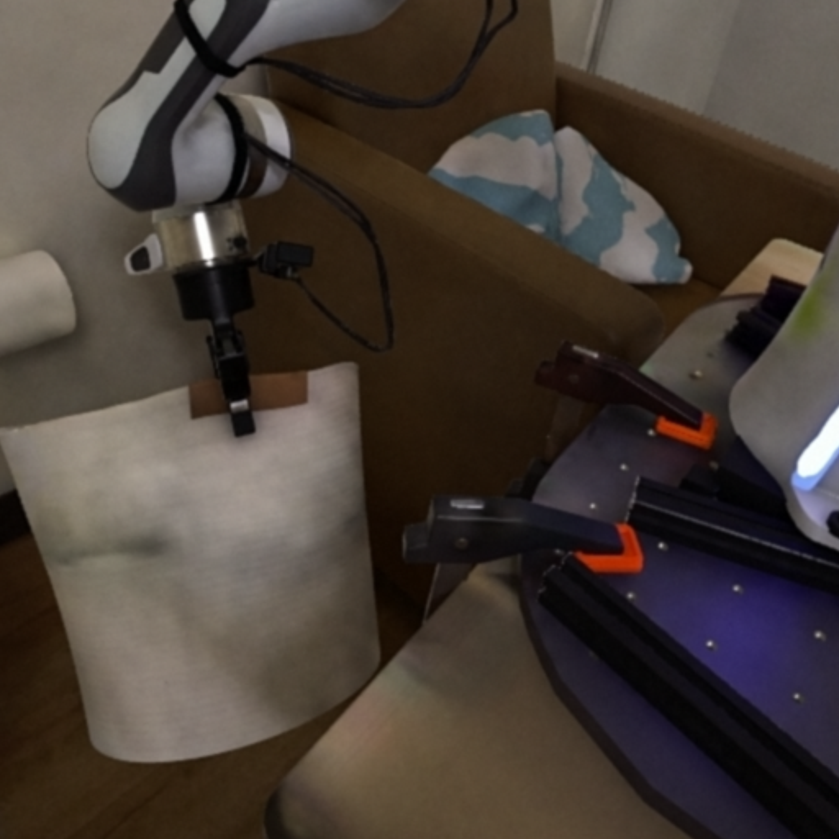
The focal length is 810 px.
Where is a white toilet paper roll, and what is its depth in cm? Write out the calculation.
Position in the image: (23, 287)
Endpoints: (0, 260), (29, 347)
Size in the image = sqrt((29 - 0)^2 + (347 - 260)^2) = 92 px
True size: about 11.4 cm
Distance from the camera = focal length * true size / size in the image = 810 * 11.4 / 92 = 100.4 cm
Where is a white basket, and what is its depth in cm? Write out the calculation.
Position in the image: (254, 608)
Endpoints: (174, 390), (257, 742)
Size in the image = sqrt((257 - 174)^2 + (742 - 390)^2) = 362 px
True size: about 37.4 cm
Distance from the camera = focal length * true size / size in the image = 810 * 37.4 / 362 = 83.7 cm
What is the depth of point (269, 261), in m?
0.80
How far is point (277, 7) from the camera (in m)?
0.58
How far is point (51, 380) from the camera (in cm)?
122.5
